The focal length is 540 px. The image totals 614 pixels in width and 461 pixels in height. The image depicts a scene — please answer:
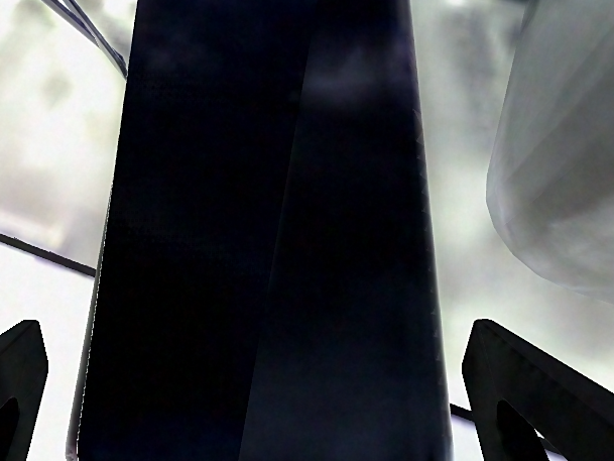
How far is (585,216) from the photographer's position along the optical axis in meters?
0.118

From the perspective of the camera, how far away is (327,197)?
5.59 inches

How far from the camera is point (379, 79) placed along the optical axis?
0.505 ft

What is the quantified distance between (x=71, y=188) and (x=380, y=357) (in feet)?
0.326

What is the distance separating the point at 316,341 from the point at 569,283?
0.218ft

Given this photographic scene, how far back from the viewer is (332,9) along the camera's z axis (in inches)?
6.48

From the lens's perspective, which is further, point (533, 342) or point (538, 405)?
point (533, 342)

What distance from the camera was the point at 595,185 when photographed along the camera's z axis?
110 mm

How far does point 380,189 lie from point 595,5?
0.059 metres

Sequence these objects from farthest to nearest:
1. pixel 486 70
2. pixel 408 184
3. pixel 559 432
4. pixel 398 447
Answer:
pixel 486 70, pixel 408 184, pixel 398 447, pixel 559 432

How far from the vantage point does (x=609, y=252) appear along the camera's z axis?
0.405 ft

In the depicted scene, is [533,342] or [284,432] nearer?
[284,432]

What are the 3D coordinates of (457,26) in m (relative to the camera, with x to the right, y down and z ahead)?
(0.048, -0.067, 0.178)

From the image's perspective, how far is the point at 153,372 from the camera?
12.6 centimetres

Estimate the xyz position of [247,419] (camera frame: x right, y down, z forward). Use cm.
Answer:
(-1.4, 4.2, 12.4)

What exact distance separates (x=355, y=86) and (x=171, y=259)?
0.071 meters

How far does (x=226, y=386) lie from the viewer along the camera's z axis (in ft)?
0.413

